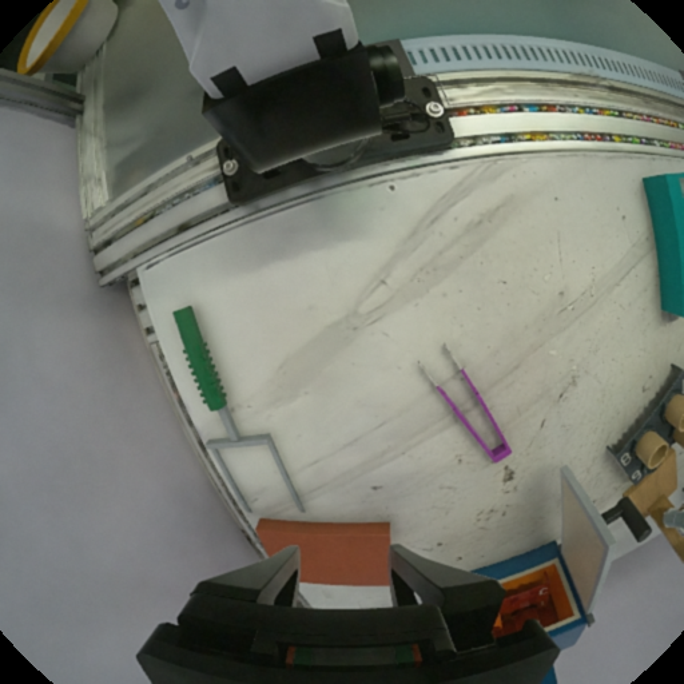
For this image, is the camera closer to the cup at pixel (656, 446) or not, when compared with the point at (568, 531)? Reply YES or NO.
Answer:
YES
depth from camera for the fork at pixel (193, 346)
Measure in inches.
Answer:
The depth is 10.7 inches.
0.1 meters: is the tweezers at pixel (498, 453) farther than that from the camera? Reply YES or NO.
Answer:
YES
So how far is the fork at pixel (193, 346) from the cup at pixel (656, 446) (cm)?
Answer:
~51.0 centimeters
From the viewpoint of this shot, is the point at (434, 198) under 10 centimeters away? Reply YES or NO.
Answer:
NO
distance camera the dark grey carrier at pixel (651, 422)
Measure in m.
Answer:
About 0.226 meters.
